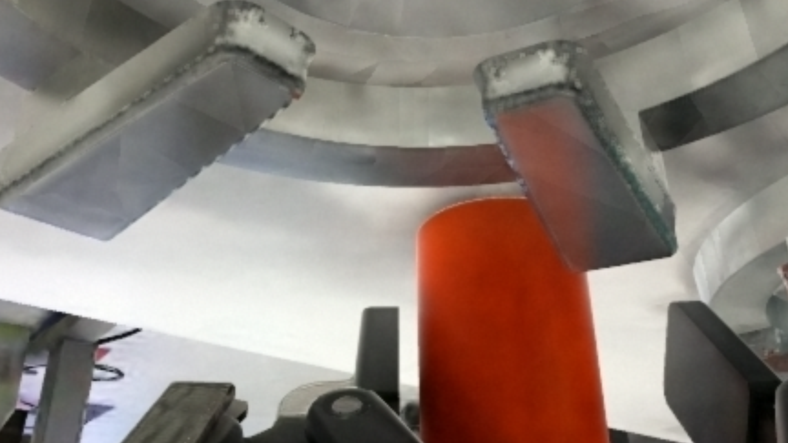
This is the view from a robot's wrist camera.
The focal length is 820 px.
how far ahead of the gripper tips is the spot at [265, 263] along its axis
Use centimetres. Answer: 2
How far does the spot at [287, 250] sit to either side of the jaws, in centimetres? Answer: left: 5
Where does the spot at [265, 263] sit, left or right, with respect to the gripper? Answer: left
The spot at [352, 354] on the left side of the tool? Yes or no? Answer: Yes
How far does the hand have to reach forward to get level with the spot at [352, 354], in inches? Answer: 3
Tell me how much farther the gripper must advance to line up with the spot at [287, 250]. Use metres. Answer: 0.02
